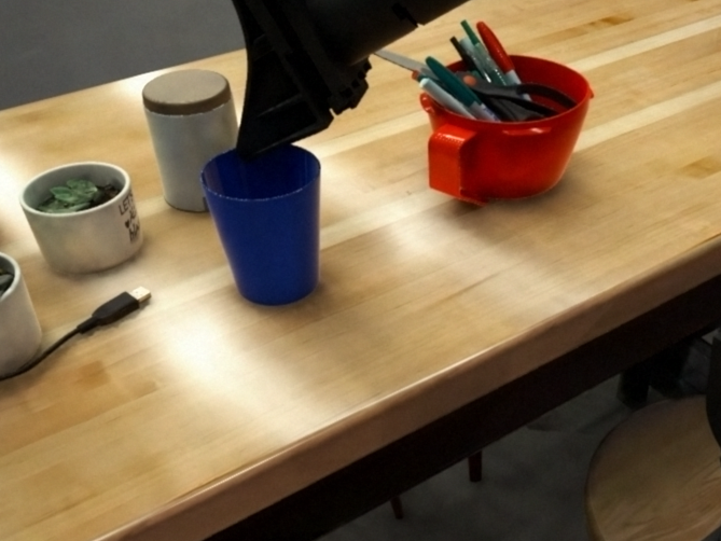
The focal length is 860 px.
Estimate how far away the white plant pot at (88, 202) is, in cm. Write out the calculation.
Physical size ~ 7.7 cm
Edges: (31, 231), (135, 205)
Size in pixels = sqrt((135 - 31)**2 + (231 - 205)**2) = 107 px
Distance from the camera = focal length * physical size / size in pixels = 860 * 7.7 / 107 = 61.9 cm
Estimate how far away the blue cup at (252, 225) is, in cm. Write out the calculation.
Physical size ~ 7.2 cm
Edges: (214, 225), (319, 225)
Size in pixels = 319 - 214 = 105 px
Distance from the camera = focal length * physical size / size in pixels = 860 * 7.2 / 105 = 59.0 cm
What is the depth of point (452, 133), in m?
0.674
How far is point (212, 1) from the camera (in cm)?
178.7
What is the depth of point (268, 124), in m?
0.586
